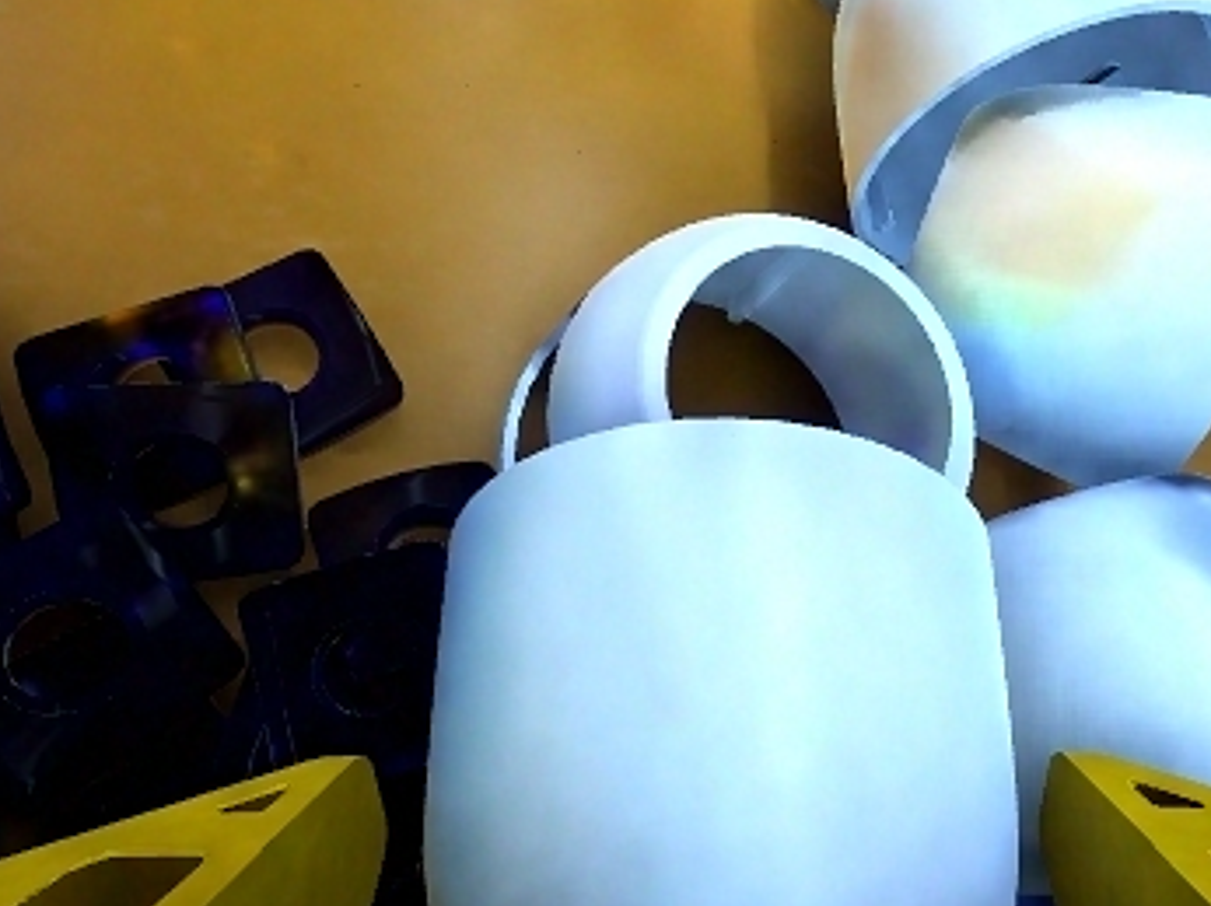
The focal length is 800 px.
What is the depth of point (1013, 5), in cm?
11.1
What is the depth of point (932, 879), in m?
0.061
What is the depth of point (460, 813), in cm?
6.8
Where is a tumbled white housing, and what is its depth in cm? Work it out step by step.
Location: (1114, 246)
Opposite edges: (1027, 461), (1166, 91)
Apparent span = √((1166 - 1027)² + (461 - 91)²) = 395 px
Physical span ≈ 5.6 cm
Distance = focal length × physical span / apparent span = 800 × 5.6 / 395 = 11.3 cm
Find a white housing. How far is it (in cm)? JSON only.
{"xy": [719, 778], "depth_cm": 6.0}
